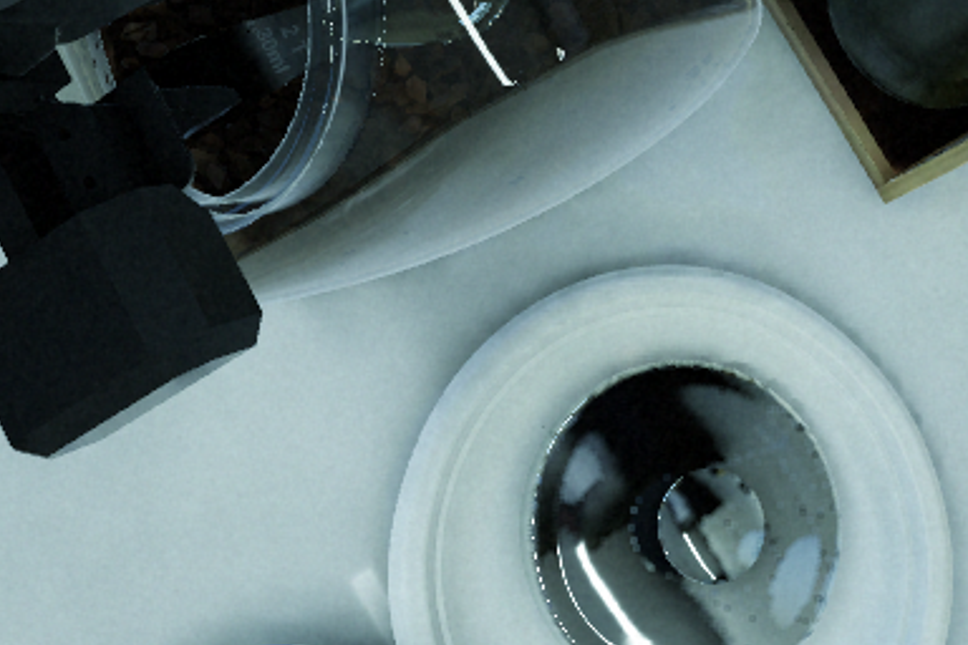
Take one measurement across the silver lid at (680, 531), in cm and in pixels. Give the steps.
Actual size ≈ 13.0 cm
Edges: (519, 531), (841, 531)
Size in pixels = 841 - 519 = 322 px
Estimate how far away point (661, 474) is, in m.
0.487
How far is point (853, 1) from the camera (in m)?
0.544
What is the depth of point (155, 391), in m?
0.266
